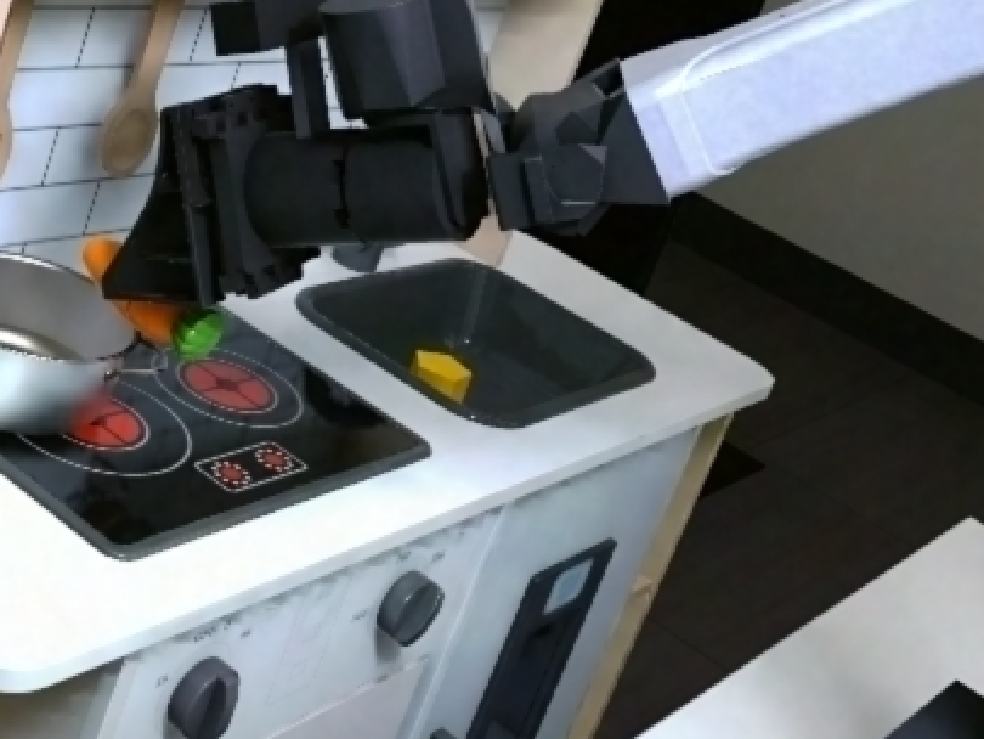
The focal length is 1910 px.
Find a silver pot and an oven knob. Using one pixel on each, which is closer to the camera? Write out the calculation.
Silver pot: at (44, 370), depth ≈ 94.7 cm
Oven knob: at (394, 611), depth ≈ 105.5 cm
Compare the depths: 94.7 < 105.5
Closer: silver pot
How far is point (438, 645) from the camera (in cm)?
114.9
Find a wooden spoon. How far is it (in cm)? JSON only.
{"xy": [117, 147], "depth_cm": 110.8}
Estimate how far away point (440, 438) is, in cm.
112.9
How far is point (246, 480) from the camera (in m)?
1.00
